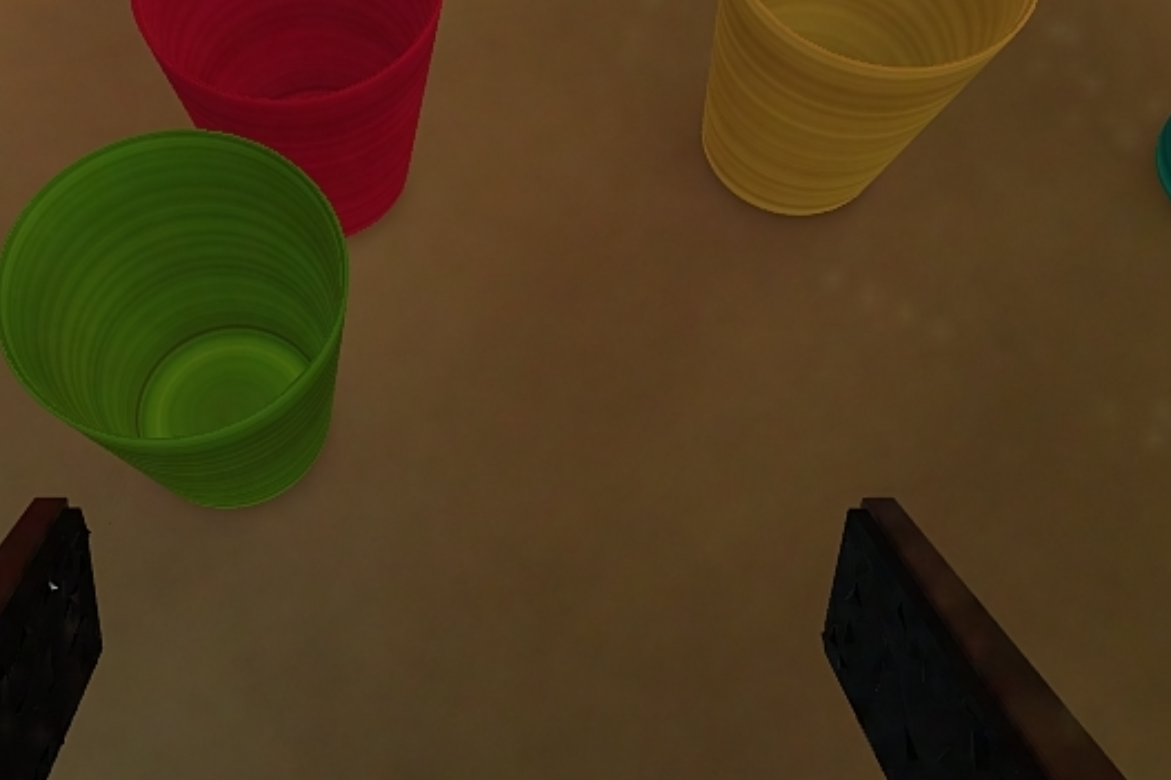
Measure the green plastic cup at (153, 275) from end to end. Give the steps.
Actual span ≈ 7.8 cm
Endpoints: (32, 197), (332, 392)
Span in the image = sqrt((332 - 32)^2 + (392 - 197)^2) = 358 px
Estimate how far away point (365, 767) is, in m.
0.283
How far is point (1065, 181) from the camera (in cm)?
34.8
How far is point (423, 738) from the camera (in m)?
0.286
